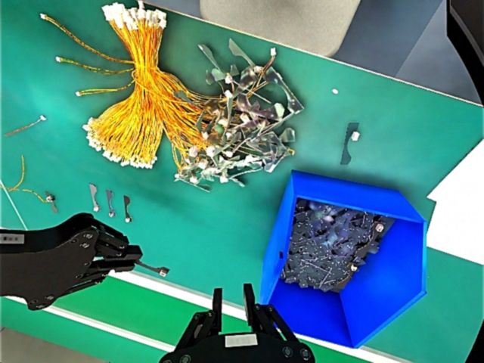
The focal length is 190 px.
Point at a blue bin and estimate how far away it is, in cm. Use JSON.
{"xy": [311, 274], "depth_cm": 27.1}
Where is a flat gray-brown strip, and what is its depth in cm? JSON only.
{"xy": [158, 270], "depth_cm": 23.7}
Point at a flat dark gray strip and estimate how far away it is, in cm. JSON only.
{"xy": [345, 155], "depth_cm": 20.8}
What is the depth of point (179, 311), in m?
0.486
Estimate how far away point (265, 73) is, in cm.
17.4
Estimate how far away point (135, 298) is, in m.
0.493
